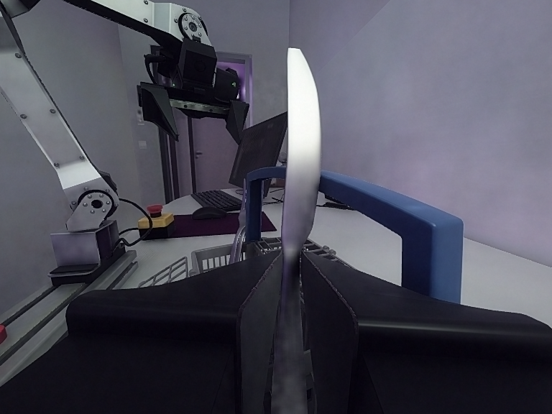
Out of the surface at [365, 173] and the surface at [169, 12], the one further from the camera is the surface at [365, 173].
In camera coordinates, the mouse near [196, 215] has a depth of 762 mm.
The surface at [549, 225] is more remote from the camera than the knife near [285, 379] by 379 mm.
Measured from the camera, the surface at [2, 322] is 245 mm away.
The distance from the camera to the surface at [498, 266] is 471 mm.
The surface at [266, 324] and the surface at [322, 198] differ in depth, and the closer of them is the surface at [266, 324].
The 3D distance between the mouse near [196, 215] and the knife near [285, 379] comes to 719 mm.
